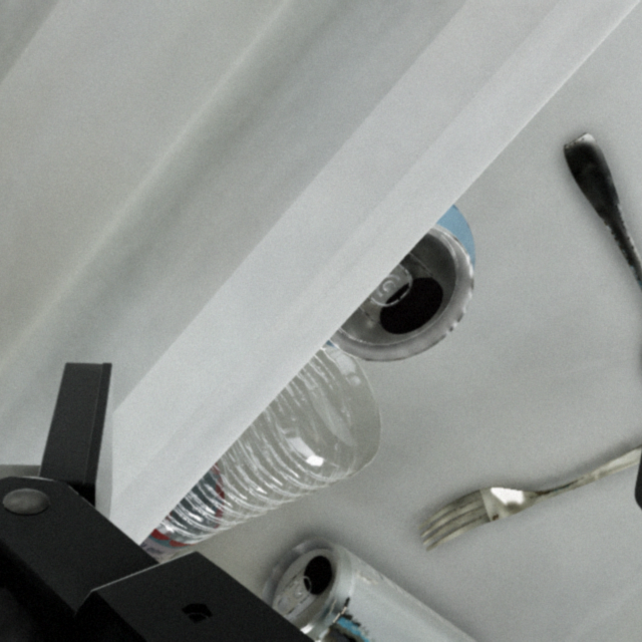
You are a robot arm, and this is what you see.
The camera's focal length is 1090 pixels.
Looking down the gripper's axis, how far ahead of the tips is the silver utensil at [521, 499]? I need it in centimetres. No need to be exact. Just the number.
34
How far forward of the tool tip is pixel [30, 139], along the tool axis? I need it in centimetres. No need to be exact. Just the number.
15
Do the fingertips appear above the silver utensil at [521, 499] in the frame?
yes
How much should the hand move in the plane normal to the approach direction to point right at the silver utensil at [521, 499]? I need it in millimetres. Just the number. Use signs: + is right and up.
(+148, -214)
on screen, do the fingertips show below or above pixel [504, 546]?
above
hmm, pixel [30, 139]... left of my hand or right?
left
